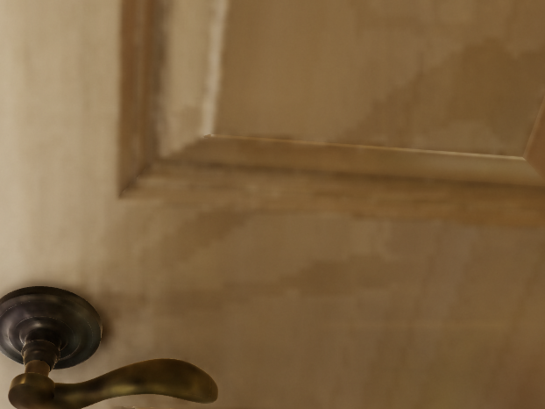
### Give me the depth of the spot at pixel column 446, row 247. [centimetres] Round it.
approx. 52 centimeters

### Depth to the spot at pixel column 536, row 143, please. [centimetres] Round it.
approx. 49 centimeters

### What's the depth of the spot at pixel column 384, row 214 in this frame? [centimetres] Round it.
approx. 51 centimeters

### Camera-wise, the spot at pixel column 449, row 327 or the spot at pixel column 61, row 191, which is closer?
the spot at pixel column 61, row 191

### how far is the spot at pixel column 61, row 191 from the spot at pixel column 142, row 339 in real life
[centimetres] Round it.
approx. 12 centimeters

